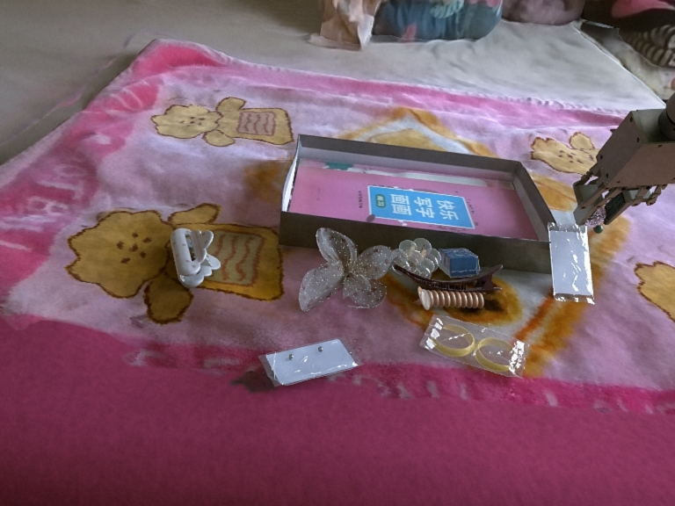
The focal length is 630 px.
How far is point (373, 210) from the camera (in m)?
0.764
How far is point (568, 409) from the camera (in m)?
0.524
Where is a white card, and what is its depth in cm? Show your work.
Location: (568, 271)
Opposite edges: (567, 224), (574, 301)
Apparent span = sqrt((574 - 567)**2 + (301 - 224)**2) = 77 px
Actual span ~ 8.7 cm
Depth = focal length * actual span / apparent span = 630 * 8.7 / 77 = 71.2 cm
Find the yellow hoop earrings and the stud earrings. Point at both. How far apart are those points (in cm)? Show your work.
Yellow hoop earrings: pixel (457, 339), depth ~ 56.5 cm
Stud earrings: pixel (281, 365), depth ~ 50.5 cm
Offset in the image plane ~ 15.3 cm
Depth offset = 56.5 - 50.5 = 6.0 cm
Distance = sqrt(offset in the image plane**2 + depth offset**2) = sqrt(15.3**2 + 6.0**2) = 16.4 cm
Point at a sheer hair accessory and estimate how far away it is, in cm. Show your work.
Location: (363, 285)
Opposite edges: (313, 268), (386, 290)
Apparent span = sqrt((386 - 313)**2 + (290 - 268)**2) = 76 px
Actual span ~ 7.5 cm
Depth = focal length * actual span / apparent span = 630 * 7.5 / 76 = 62.2 cm
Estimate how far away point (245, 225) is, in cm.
71.7
